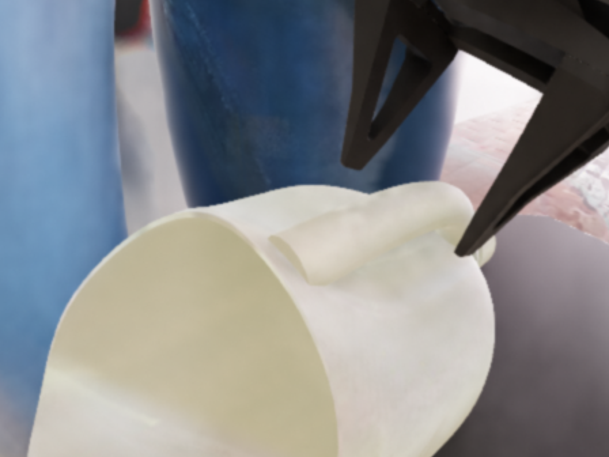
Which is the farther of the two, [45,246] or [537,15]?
[45,246]

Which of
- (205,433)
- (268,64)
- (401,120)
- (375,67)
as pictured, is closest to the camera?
(375,67)

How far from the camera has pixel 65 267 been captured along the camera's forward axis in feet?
0.827

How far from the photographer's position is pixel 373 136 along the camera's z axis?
17.6 centimetres

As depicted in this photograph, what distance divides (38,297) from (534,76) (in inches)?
11.72

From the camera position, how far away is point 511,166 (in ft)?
0.385

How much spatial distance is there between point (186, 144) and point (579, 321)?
0.437 metres

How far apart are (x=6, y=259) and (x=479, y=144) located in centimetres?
135.6

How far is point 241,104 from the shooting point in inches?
15.43

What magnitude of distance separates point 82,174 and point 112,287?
0.116 metres

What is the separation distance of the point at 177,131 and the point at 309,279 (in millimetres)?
405

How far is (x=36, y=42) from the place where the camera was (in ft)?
0.590

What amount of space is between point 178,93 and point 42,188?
0.250 meters

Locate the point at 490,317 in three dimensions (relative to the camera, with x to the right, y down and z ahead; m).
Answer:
(0.077, 0.038, 0.161)

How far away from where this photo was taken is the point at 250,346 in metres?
0.241

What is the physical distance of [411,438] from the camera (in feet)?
0.377

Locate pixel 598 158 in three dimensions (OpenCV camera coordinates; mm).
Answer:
(1065, -241, 1240)

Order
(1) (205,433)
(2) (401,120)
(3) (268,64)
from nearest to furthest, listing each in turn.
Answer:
(2) (401,120), (1) (205,433), (3) (268,64)

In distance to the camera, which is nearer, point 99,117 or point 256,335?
point 256,335

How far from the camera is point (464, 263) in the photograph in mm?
194

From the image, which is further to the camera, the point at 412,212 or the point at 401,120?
the point at 401,120

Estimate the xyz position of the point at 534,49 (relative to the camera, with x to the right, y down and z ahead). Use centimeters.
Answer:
(7.3, -5.6, 11.0)

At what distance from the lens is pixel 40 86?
193 mm
